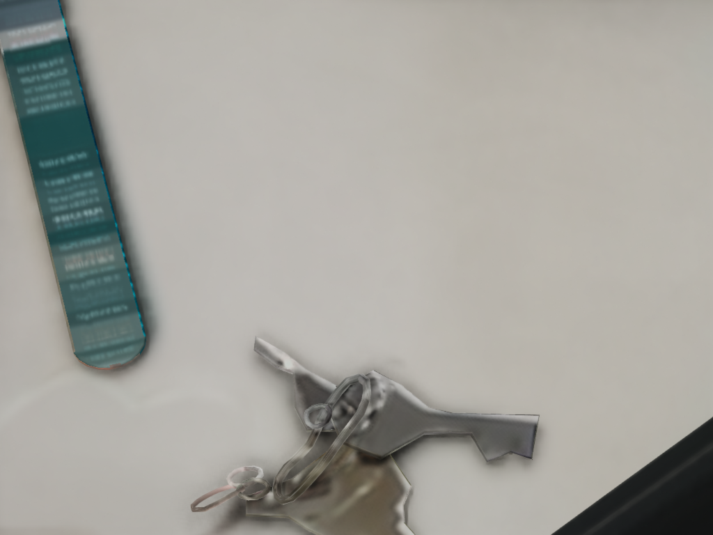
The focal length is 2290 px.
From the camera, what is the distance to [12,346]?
1.610 feet

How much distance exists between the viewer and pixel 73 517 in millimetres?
473

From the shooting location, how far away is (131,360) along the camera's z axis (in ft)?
1.603

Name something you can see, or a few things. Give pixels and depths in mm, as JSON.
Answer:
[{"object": "keys", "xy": [328, 494], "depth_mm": 475}, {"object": "green printed strip", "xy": [106, 277], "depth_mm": 497}]

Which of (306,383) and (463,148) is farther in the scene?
(463,148)

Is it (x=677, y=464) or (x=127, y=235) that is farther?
(x=127, y=235)

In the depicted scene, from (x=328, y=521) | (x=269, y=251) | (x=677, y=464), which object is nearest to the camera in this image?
(x=677, y=464)

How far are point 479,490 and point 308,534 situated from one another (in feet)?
0.122

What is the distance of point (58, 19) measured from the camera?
528 mm

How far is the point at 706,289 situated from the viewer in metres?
0.505

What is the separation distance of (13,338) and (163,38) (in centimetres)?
8.3

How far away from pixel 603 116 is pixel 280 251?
82 mm

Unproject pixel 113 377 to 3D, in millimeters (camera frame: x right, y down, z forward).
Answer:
(-52, 24, 488)

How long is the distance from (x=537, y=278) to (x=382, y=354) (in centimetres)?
3.9

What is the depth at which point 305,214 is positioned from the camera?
50.9cm

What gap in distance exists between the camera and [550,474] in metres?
0.482

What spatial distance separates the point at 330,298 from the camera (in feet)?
1.639

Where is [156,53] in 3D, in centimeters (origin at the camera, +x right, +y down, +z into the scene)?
(-4.6, -4.9, 52.8)
